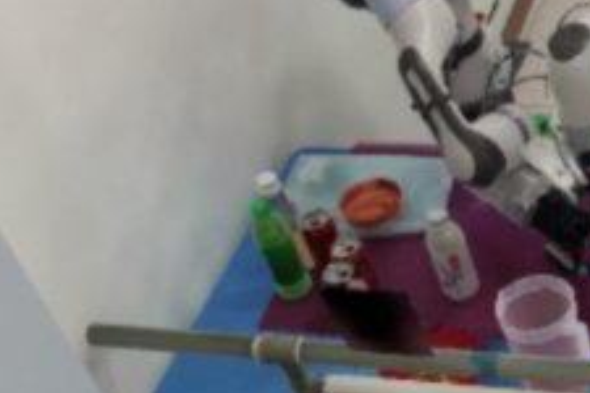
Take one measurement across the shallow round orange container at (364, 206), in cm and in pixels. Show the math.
Real size ≈ 12.4 cm
Edges: (343, 217), (401, 188)
Size in the image = √((401 - 343)² + (217 - 188)²) = 65 px
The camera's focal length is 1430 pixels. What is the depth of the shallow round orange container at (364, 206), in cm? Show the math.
Depth = focal length · real size / size in the image = 1430 · 12.4 / 65 = 272.8 cm
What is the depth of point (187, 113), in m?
2.634
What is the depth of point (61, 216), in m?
2.289
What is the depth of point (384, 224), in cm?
271.6
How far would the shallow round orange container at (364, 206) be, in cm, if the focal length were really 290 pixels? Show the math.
Depth = focal length · real size / size in the image = 290 · 12.4 / 65 = 55.3 cm
